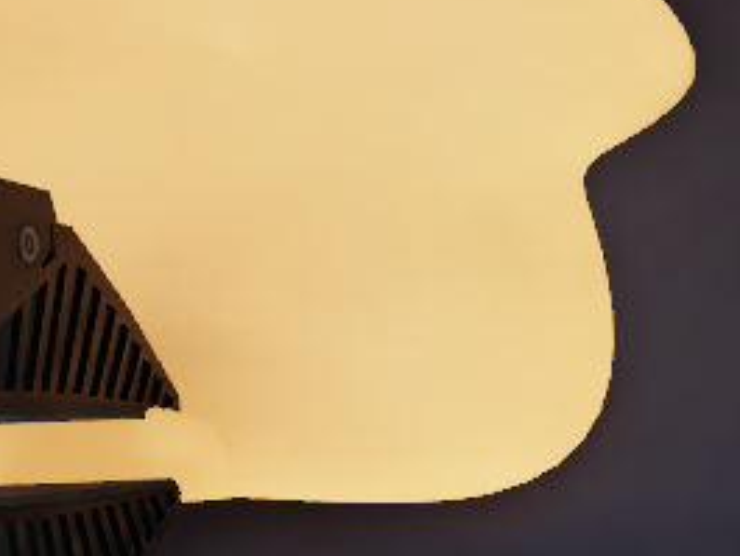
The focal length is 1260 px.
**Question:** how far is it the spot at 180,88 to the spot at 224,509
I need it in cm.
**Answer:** approximately 8.1 cm

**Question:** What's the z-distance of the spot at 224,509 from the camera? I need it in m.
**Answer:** approximately 0.220 m

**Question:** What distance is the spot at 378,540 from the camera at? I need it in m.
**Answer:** approximately 0.213 m

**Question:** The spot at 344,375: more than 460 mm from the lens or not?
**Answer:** no

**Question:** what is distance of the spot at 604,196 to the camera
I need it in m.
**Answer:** approximately 0.241 m

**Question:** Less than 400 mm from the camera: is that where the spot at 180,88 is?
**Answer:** yes

